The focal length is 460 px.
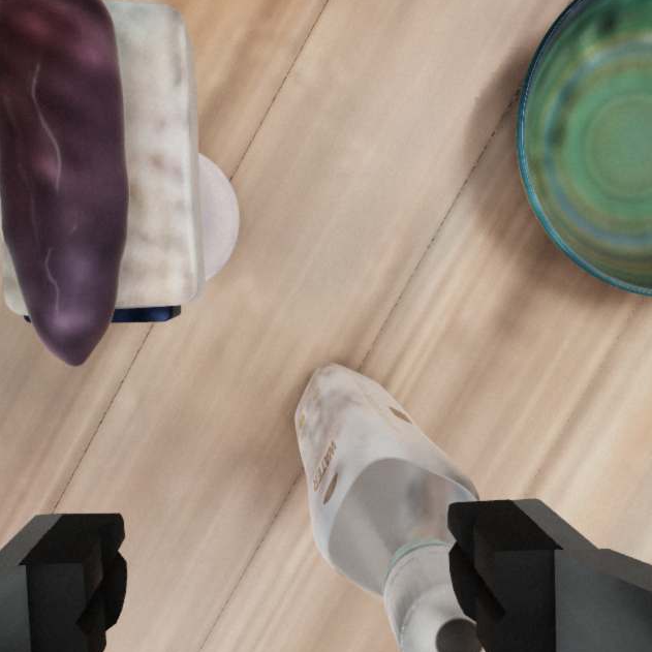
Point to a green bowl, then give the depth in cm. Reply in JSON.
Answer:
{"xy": [651, 130], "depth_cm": 34.4}

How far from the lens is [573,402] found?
14.51 inches

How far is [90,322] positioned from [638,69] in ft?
1.277

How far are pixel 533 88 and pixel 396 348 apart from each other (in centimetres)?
19.2

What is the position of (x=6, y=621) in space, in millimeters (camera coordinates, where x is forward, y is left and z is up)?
(61, 44, -41)

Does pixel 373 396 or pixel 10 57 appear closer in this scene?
pixel 10 57

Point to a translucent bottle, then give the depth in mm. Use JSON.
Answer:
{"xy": [347, 439], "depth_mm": 201}

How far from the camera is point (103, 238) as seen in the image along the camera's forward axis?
0.135 metres

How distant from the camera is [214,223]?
0.274m

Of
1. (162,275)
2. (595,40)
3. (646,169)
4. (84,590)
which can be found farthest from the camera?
(646,169)

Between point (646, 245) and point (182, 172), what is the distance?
12.94 inches

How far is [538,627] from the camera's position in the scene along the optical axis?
2.86 inches

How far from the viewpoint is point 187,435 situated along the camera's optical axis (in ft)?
1.102

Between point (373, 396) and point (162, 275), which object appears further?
point (373, 396)

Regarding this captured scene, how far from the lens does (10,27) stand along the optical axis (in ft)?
0.366

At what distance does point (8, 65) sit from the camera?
0.366 feet

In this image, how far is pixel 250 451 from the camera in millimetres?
343

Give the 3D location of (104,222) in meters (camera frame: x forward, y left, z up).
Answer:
(0.134, 0.070, 0.033)

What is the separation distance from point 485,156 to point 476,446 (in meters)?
0.211
